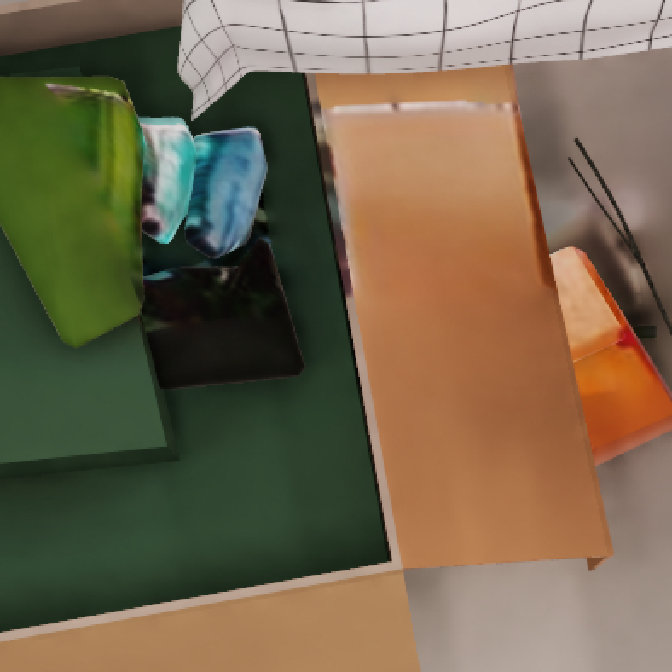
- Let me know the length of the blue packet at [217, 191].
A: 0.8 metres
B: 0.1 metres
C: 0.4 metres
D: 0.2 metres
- B: 0.1 metres
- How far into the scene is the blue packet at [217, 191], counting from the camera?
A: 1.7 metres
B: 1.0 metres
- A: 1.7 metres
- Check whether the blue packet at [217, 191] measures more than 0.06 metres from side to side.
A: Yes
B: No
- B: No
